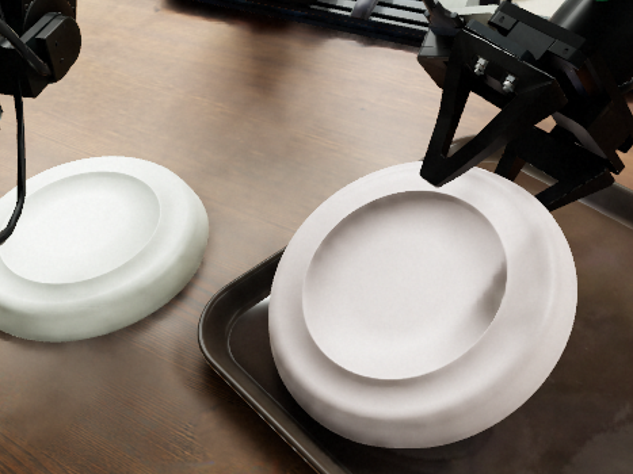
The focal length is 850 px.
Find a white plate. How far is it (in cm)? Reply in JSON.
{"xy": [466, 294], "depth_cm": 46.6}
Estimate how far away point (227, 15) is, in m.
0.868
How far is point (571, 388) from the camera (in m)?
0.486
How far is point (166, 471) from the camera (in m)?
0.488
